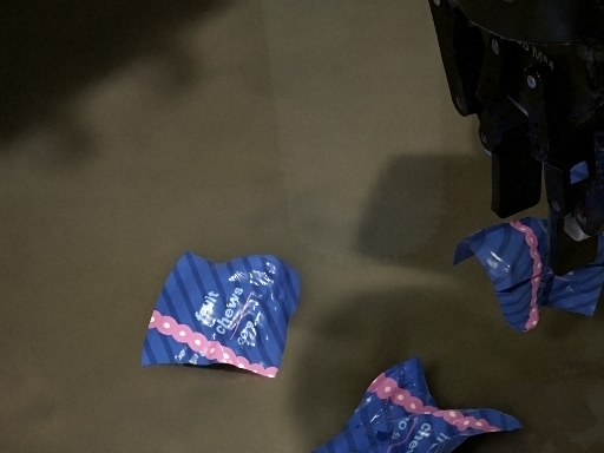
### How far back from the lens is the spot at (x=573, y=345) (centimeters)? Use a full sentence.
The range from the camera to the spot at (x=573, y=345) is 64.7 cm.

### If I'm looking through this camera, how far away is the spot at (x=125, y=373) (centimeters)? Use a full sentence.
The photo places the spot at (x=125, y=373) at a depth of 66.3 cm.

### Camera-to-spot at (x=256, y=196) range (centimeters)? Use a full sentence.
The estimated depth of the spot at (x=256, y=196) from the camera is 74.6 cm.

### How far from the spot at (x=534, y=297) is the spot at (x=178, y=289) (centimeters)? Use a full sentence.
The distance from the spot at (x=178, y=289) to the spot at (x=534, y=297) is 18.4 cm.

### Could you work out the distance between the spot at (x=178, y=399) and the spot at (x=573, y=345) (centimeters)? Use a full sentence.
The spot at (x=178, y=399) and the spot at (x=573, y=345) sit about 18.4 cm from each other.

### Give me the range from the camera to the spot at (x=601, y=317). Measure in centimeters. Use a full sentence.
Seen from the camera, the spot at (x=601, y=317) lies at a depth of 65.8 cm.

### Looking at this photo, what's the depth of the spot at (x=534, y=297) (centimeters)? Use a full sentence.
The estimated depth of the spot at (x=534, y=297) from the camera is 60.2 cm.

